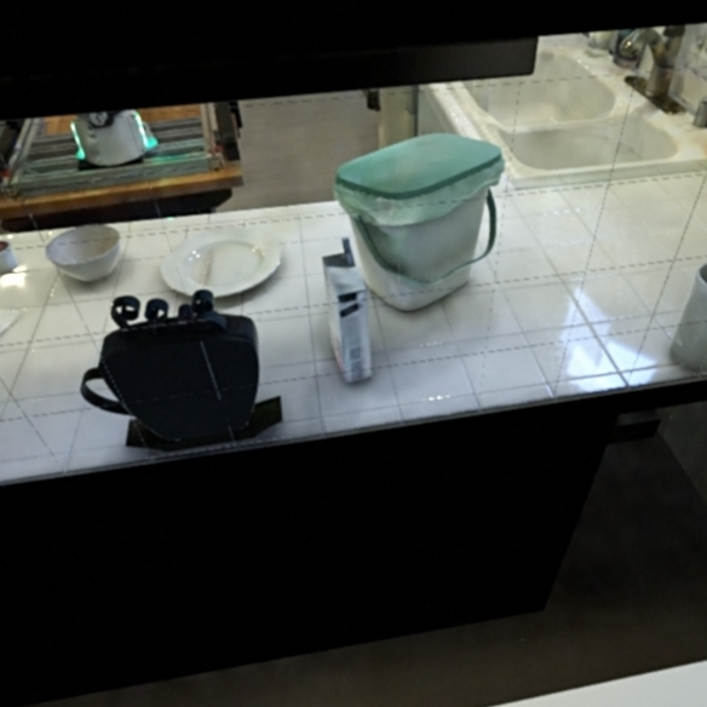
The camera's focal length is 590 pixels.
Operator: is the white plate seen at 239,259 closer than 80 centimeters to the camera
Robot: nope
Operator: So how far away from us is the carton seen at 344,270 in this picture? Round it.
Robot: 80 centimeters
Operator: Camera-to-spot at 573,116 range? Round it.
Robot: 186 centimeters
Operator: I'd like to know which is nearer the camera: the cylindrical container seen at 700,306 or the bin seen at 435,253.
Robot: the cylindrical container
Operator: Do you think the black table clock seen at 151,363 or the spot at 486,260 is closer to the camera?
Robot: the black table clock seen at 151,363
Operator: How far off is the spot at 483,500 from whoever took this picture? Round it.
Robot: 104 centimeters
